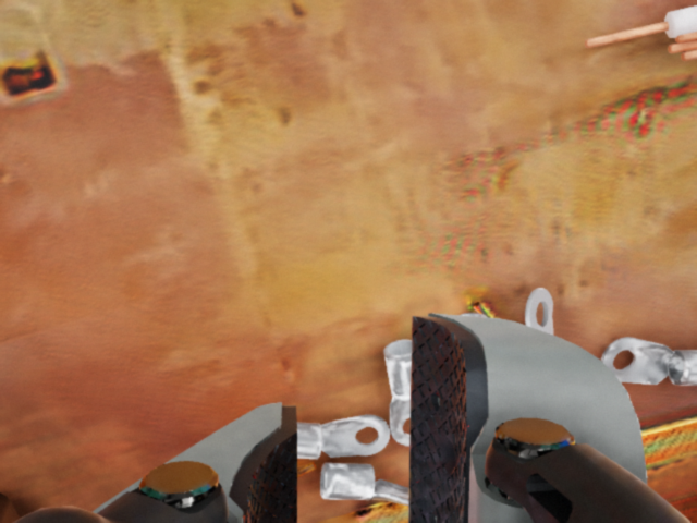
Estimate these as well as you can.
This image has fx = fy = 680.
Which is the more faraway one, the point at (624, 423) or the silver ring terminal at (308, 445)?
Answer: the silver ring terminal at (308, 445)
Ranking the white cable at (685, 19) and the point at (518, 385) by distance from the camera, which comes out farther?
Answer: the white cable at (685, 19)
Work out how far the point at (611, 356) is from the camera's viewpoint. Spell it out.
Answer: one hundred ninety-six millimetres
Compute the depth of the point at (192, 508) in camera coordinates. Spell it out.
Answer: sixty-eight millimetres
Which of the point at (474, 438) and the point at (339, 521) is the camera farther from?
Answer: the point at (339, 521)
